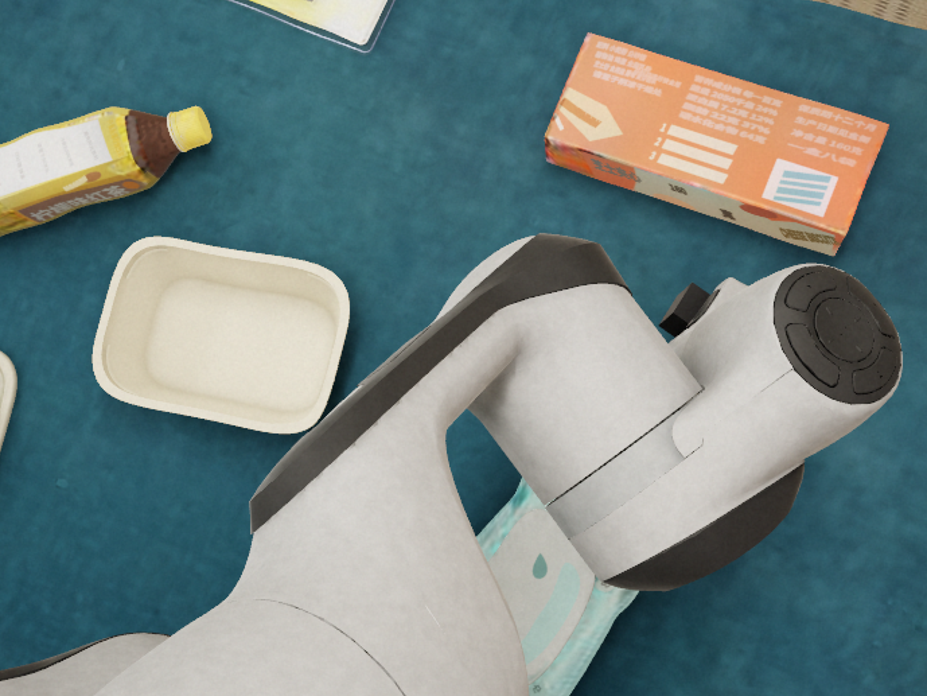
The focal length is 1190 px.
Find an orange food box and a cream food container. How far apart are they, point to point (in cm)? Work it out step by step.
Orange food box: pixel (795, 171), depth ≈ 84.8 cm
Cream food container: pixel (283, 366), depth ≈ 91.9 cm
Difference across the image ≈ 40.1 cm
Depth difference = 91.9 - 84.8 = 7.1 cm
Total distance = sqrt(difference across the image^2 + depth difference^2) = sqrt(40.1^2 + 7.1^2) = 40.7 cm
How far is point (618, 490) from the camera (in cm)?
53.3
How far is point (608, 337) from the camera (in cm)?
54.5
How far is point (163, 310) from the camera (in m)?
0.94
